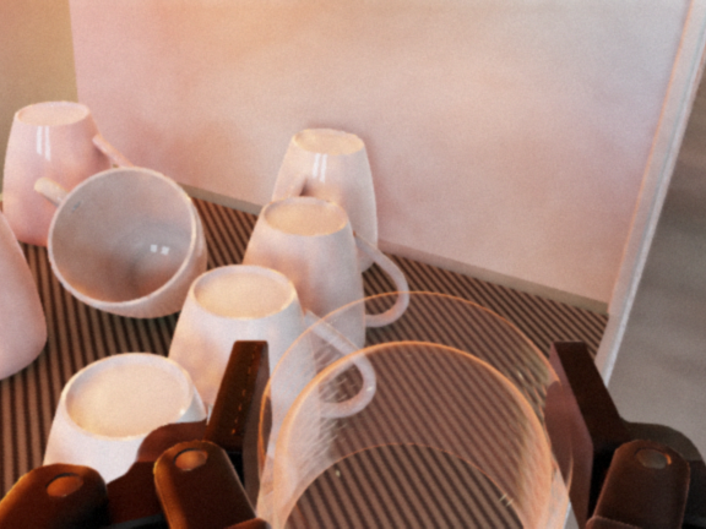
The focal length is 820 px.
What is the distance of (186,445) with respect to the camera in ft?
0.443

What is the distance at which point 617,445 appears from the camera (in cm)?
13.8

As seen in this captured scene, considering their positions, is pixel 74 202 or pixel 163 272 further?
pixel 163 272

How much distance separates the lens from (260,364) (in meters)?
0.162

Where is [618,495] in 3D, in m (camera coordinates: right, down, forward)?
(0.040, 0.035, 0.122)

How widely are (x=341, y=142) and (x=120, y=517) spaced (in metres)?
0.443

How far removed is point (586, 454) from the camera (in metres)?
0.143

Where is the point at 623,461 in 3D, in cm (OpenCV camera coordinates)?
(4.3, 3.1, 12.9)

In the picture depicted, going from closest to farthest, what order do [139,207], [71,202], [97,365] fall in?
[97,365]
[71,202]
[139,207]

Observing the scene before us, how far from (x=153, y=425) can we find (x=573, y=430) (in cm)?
18.6

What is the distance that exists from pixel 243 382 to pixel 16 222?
0.455 metres

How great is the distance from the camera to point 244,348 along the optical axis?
0.553ft

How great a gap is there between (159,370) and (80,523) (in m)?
0.205

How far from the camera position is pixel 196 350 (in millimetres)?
364

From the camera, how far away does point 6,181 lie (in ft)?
1.827

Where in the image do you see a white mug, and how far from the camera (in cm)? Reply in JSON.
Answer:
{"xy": [136, 261], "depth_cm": 50.2}

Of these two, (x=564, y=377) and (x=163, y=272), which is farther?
(x=163, y=272)

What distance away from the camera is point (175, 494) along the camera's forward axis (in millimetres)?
124
